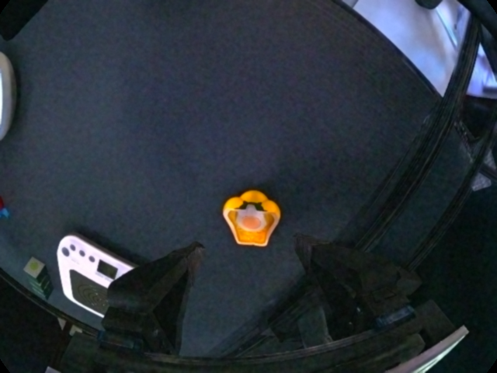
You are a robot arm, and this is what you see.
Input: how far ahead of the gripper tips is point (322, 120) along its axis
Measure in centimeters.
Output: 5.1 cm
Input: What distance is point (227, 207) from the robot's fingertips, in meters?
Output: 0.039 m
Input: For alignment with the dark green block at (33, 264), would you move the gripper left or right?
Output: left
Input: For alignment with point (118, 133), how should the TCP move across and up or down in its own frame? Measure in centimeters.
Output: left 11.4 cm, up 7.8 cm
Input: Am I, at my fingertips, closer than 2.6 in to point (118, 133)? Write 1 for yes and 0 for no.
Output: 0
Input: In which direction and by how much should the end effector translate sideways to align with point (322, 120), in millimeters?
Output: right 67 mm
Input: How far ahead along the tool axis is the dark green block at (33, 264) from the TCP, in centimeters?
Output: 4.9 cm
